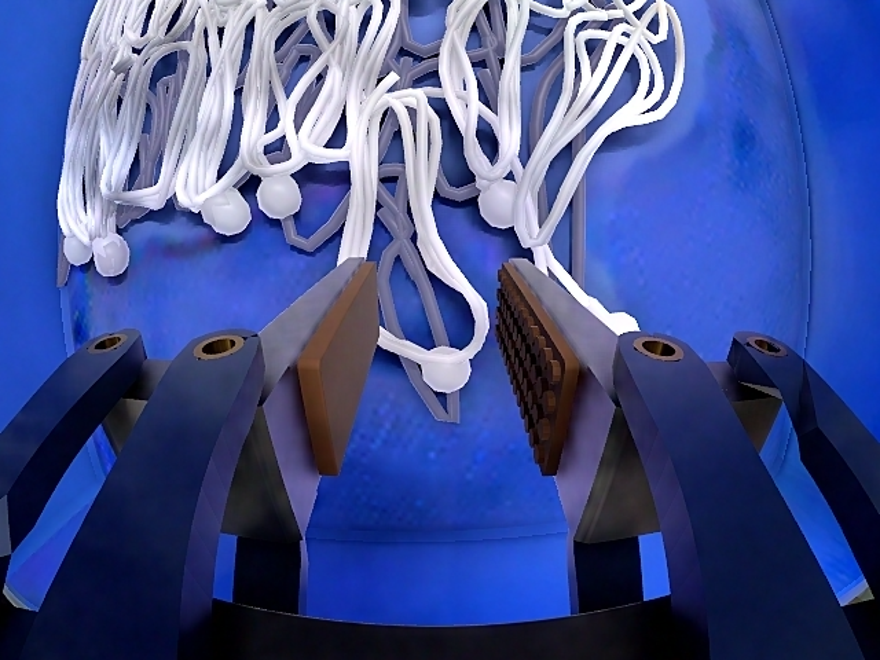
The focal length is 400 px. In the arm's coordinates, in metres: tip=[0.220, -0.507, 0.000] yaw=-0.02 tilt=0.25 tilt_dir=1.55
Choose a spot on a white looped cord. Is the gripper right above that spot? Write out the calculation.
White looped cord: at (366, 176)
Spot straight below the gripper: (436, 291)
Offset right in the image ≈ -0.023 m
Offset up in the image ≈ 0.039 m
Image right, in the arm's axes = (cos(yaw), sin(yaw)) = (cos(-0.02), sin(-0.02)) = (1.000, -0.020)
Image up, in the arm's axes = (-sin(yaw), cos(yaw)) = (0.020, 1.000)
Move = offset right × image right + offset up × image up = -0.023 × (1.000, -0.020) + 0.039 × (0.020, 1.000) = (-0.022, 0.039) m
New position = tip + move = (0.220, -0.507) + (-0.022, 0.039) = (0.198, -0.468) m
Distance to move = √((-0.022)² + 0.039²) = 0.045 m
Lined up (within 0.02 m)? 0.045 ≥ 0.02, so no
